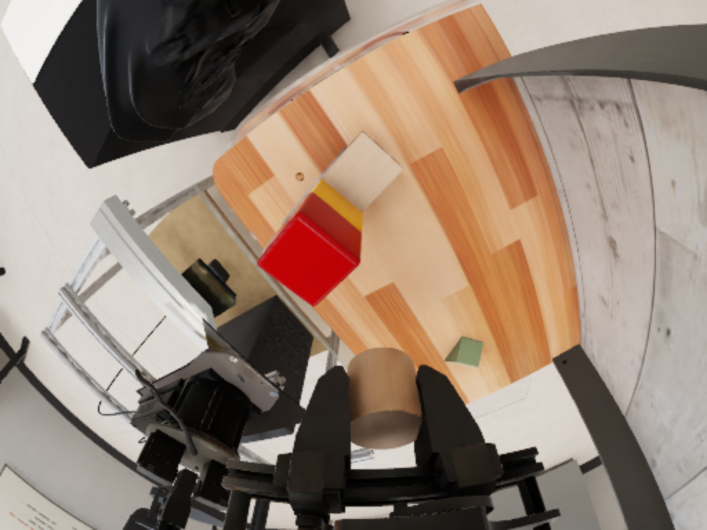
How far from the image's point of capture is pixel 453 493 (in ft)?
0.21

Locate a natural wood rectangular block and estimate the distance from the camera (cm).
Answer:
(373, 173), 15.2 cm

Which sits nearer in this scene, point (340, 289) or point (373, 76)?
point (373, 76)

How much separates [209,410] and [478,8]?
0.43m

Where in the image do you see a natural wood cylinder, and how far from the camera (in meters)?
(388, 391), 0.094 meters

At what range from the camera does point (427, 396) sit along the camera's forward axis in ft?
0.31

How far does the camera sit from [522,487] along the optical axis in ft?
0.22

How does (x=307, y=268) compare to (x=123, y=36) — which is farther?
(x=123, y=36)

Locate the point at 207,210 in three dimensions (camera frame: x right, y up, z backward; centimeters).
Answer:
(-33.1, 12.4, -62.9)

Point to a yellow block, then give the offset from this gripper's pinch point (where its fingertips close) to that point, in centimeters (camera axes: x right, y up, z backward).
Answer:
(337, 202), offset (-1.9, 7.8, -3.1)

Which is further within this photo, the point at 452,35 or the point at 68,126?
the point at 68,126

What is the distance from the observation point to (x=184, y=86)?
273 millimetres

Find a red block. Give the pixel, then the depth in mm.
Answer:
[310,264], 111 mm

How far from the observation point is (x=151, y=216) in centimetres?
42.0

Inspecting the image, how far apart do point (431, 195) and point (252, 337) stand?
0.51m

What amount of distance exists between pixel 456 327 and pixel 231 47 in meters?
0.41

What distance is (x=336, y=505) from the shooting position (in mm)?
69

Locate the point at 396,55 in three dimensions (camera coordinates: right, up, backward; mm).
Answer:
(31, 148, -179)

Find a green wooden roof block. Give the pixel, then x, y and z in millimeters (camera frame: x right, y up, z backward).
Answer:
[468,348], at (120, -87, -294)

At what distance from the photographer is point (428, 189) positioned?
0.23 meters

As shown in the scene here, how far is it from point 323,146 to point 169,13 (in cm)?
20.2

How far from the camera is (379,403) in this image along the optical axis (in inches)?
3.54
